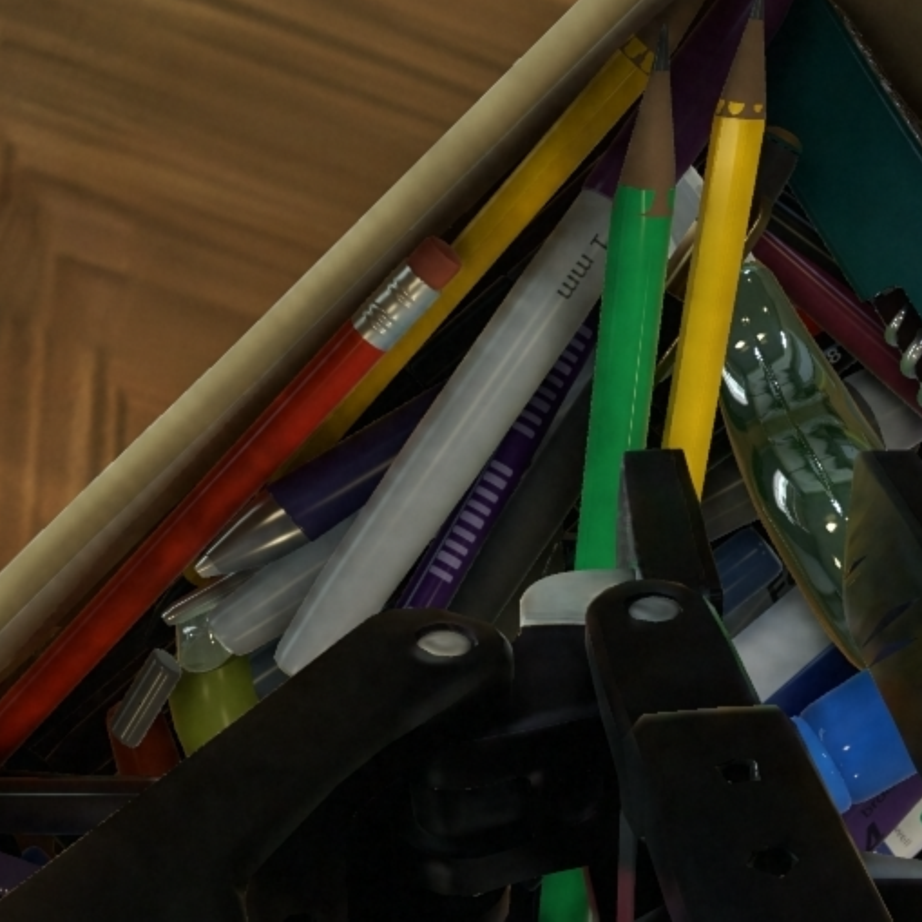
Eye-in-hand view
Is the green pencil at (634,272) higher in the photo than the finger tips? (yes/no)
Yes
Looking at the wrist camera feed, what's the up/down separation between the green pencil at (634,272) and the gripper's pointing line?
Up by 21 mm
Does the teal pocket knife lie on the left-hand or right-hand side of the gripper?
Right
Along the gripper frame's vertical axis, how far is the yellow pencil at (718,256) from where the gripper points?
Up by 22 mm
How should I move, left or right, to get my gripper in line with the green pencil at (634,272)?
Left
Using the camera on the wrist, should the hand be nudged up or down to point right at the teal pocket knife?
Up
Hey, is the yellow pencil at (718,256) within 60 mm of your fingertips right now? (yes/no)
Yes
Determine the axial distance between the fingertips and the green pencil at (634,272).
37 mm
